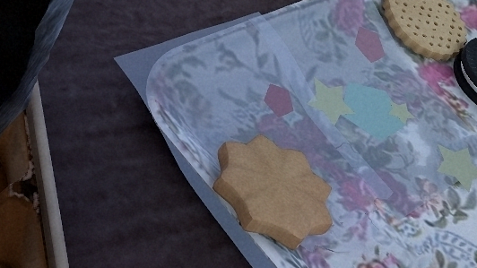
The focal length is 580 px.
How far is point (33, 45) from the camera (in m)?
0.097
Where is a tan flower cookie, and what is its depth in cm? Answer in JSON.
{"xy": [281, 194], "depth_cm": 18.7}
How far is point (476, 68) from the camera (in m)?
0.266
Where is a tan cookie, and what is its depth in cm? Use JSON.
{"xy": [439, 24], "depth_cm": 28.4}
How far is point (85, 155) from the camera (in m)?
0.196
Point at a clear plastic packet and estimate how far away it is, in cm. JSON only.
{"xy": [407, 170], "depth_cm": 23.1}
